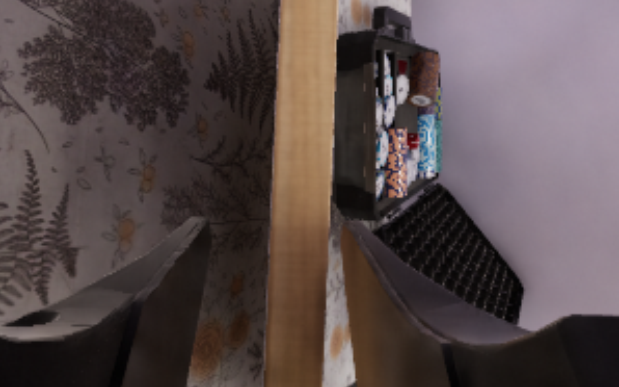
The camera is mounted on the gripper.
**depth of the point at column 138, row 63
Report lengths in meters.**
0.293

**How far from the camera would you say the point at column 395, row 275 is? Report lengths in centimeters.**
10.6

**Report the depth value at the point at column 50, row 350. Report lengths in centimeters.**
5.9

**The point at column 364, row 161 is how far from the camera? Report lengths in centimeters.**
54.0

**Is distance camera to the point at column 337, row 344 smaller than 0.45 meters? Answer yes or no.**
no

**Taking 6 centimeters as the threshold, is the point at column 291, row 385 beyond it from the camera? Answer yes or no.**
yes

